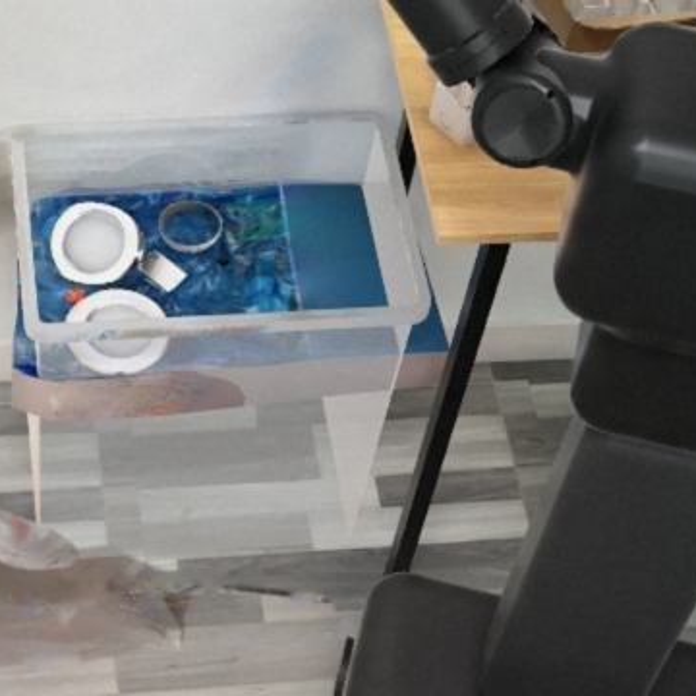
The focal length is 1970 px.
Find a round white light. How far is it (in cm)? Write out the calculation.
Pixel: (89, 234)
Endpoints: (41, 243), (145, 243)
Apparent span = 145 - 41 = 104 px
Actual span ≈ 13.1 cm
Distance = focal length · actual span / apparent span = 1970 · 13.1 / 104 = 248.1 cm
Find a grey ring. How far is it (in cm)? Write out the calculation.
Pixel: (190, 248)
Endpoints: (158, 227), (222, 227)
Apparent span = 222 - 158 = 64 px
Actual span ≈ 8.2 cm
Distance = focal length · actual span / apparent span = 1970 · 8.2 / 64 = 252.4 cm
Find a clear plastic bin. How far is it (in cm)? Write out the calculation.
Pixel: (145, 464)
Endpoints: (34, 342), (425, 318)
Apparent span = √((425 - 34)² + (342 - 318)²) = 392 px
Actual span ≈ 45.9 cm
Distance = focal length · actual span / apparent span = 1970 · 45.9 / 392 = 230.7 cm
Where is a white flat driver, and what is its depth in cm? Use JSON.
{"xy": [163, 273], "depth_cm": 248.4}
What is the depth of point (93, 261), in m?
2.47
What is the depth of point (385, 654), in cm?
236.5
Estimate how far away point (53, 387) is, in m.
2.36
